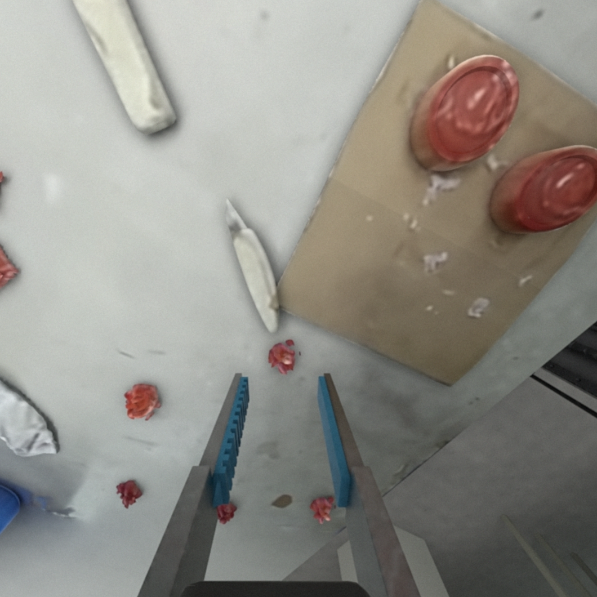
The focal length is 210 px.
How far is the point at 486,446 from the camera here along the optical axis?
1403 millimetres

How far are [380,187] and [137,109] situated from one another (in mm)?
128

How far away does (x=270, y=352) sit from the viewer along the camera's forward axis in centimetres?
14.7

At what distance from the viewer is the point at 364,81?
0.100m

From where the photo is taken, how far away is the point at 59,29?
82mm

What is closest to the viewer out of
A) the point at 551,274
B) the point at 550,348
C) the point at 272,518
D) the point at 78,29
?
the point at 78,29

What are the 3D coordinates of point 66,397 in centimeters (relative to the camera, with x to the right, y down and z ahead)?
(-18.2, 7.5, 15.1)

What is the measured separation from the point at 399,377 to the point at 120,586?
39.4cm

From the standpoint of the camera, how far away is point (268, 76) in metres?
0.096

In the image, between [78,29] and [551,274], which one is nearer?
[78,29]

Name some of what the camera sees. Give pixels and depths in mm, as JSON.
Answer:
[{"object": "white knife", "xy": [128, 49], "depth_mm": 81}, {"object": "red cap", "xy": [458, 129], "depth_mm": 97}]

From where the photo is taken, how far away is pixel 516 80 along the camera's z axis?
9.0cm

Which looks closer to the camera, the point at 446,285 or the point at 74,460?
the point at 446,285

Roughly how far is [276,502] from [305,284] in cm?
21.3

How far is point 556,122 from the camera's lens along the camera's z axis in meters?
0.111

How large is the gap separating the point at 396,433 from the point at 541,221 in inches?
6.71

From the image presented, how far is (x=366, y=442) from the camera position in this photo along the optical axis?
7.32 inches

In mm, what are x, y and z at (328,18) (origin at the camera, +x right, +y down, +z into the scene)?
(13, -132, 91)
